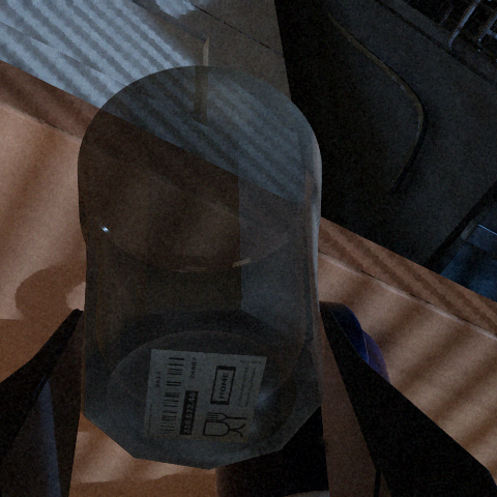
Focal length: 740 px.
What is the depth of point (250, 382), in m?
0.179
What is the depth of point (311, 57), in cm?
72.7
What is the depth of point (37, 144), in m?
0.282
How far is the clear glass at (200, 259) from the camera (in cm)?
22.0
